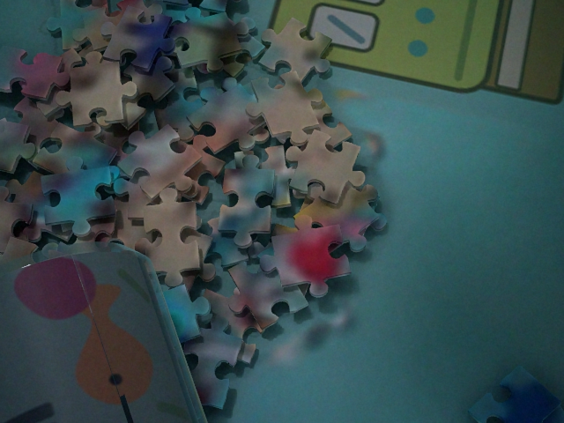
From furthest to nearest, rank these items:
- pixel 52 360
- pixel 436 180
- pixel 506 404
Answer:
pixel 436 180
pixel 506 404
pixel 52 360

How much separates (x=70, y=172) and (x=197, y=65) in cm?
4.8

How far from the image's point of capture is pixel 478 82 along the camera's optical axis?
0.913ft

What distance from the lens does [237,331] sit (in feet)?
0.81

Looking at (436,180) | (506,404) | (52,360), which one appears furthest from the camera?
(436,180)

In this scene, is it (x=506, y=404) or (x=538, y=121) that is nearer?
(x=506, y=404)

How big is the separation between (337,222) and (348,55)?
2.12 inches

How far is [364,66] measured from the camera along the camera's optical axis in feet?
0.92

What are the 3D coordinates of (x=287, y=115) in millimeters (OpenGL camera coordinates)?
(2, 25, -264)

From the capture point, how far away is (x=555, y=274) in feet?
0.84

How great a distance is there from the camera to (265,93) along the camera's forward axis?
26.6 cm

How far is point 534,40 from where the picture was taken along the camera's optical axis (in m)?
0.28

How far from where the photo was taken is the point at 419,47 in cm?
28.2

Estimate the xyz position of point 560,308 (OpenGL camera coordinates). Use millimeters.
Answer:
(71, -25, -253)

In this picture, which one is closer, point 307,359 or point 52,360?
point 52,360

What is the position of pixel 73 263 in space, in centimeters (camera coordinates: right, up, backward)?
(-4.3, -1.1, -20.4)

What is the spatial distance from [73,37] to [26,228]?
57 millimetres

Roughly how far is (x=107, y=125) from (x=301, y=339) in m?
0.08

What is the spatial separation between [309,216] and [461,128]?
0.168ft

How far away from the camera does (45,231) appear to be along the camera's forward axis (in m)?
0.26

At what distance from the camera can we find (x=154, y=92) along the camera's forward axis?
268 millimetres
